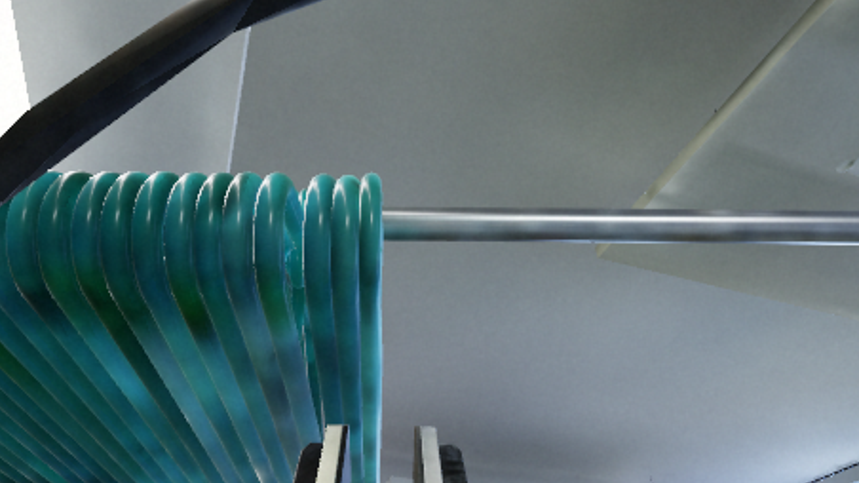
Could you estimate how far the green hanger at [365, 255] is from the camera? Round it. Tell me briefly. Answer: Close to 17 cm.
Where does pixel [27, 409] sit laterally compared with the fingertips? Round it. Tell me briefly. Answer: Something like 14 cm to the left.
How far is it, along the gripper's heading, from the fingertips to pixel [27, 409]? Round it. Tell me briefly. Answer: Close to 5 cm.
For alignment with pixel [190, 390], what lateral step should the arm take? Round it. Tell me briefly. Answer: Something like 7 cm to the left.
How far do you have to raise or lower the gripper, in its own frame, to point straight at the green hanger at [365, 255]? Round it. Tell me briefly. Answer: The gripper should go 6 cm up.
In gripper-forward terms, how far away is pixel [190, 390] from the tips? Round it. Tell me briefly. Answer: That'd be 4 cm.
